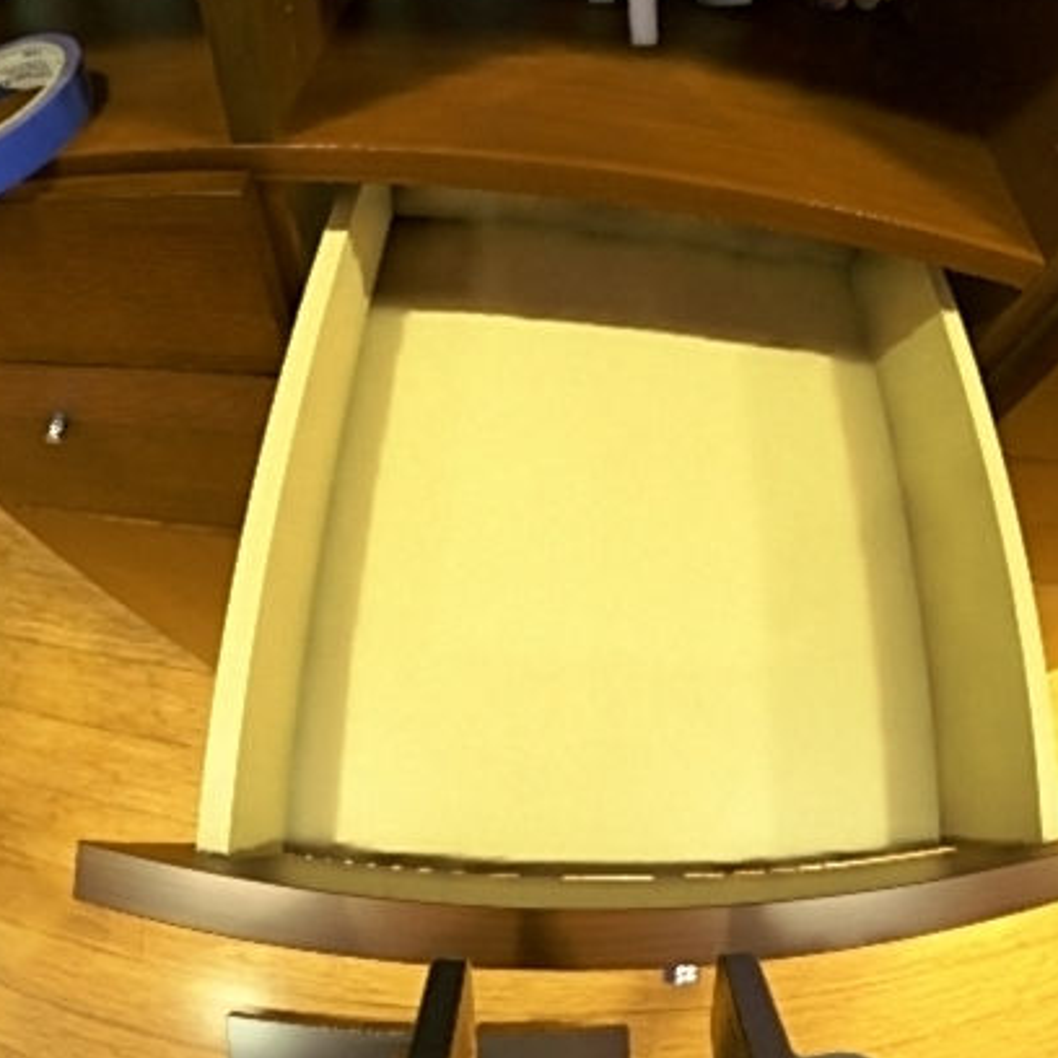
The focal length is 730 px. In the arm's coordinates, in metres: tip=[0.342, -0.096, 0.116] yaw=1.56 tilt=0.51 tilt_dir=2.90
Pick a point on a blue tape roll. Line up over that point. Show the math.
Blue tape roll: at (68, 84)
Where the gripper would land: (562, 947)
Gap right in the image ≈ -0.209 m
Gap up in the image ≈ 0.277 m
Image right, in the arm's axes = (cos(yaw), sin(yaw)) = (cos(1.56), sin(1.56)) = (0.011, 1.000)
Image up, in the arm's axes = (-sin(yaw), cos(yaw)) = (-1.000, 0.011)
Move = gap right · image right + gap up · image up = -0.209 · (0.011, 1.000) + 0.277 · (-1.000, 0.011) = (-0.279, -0.206) m
Target = tip + move = (0.342, -0.096) + (-0.279, -0.206) = (0.063, -0.302) m
Distance to move = √((-0.279)² + (-0.206)²) = 0.347 m
Lined up before the move (within 0.02 m)? 0.347 ≥ 0.02, so no
